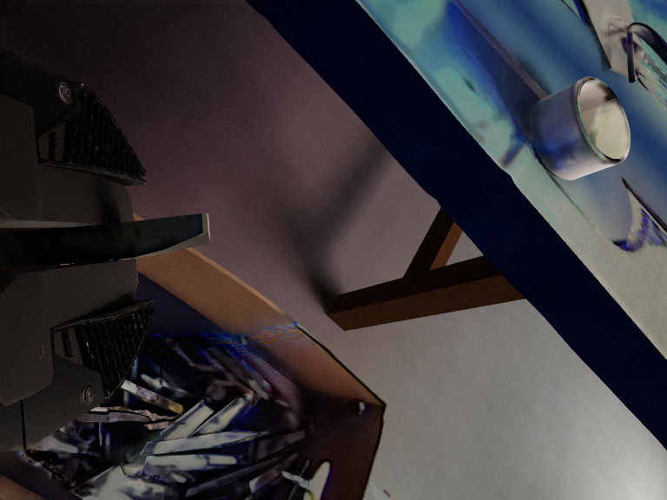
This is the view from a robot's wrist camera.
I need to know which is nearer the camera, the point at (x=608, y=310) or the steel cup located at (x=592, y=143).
The steel cup located at (x=592, y=143)
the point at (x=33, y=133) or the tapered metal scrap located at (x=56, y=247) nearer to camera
The point at (x=33, y=133)
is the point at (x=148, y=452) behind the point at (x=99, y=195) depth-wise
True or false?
True
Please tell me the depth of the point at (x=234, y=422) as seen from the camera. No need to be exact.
30 inches
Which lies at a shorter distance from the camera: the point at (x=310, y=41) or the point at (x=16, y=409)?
The point at (x=16, y=409)
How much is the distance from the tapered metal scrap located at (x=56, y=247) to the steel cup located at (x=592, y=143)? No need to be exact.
10 inches
